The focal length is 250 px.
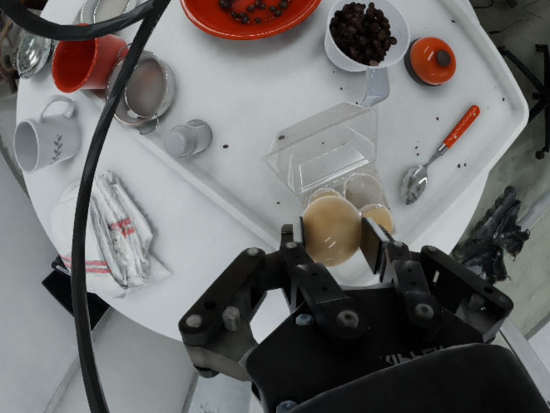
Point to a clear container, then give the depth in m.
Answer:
(353,10), 0.190 m

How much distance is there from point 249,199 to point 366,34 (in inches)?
10.05

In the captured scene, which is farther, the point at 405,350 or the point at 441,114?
the point at 441,114

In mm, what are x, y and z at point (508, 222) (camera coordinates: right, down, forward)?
(1277, 70, 962)

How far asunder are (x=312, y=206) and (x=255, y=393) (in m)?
0.123

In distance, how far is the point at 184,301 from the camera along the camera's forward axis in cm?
43.5

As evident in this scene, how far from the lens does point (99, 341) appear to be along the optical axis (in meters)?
0.533

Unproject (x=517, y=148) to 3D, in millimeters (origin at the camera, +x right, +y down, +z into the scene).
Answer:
(1320, -345, 909)

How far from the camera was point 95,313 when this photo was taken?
1.866 ft

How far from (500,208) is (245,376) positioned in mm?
1547

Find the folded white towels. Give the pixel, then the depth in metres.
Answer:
[122, 221], 0.327 metres

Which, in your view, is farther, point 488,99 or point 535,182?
point 535,182

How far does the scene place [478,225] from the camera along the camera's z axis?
3.520 ft

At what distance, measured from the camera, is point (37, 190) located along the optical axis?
368 mm

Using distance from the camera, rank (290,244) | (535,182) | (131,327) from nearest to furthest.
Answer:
(290,244) < (131,327) < (535,182)

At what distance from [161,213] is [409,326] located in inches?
14.87

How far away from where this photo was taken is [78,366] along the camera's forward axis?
1.391 ft

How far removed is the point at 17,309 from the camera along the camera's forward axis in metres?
0.367

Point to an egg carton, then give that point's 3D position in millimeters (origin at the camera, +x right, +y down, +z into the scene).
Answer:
(347,161), at (82, -52, 277)

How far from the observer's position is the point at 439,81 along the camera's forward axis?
24.1 centimetres
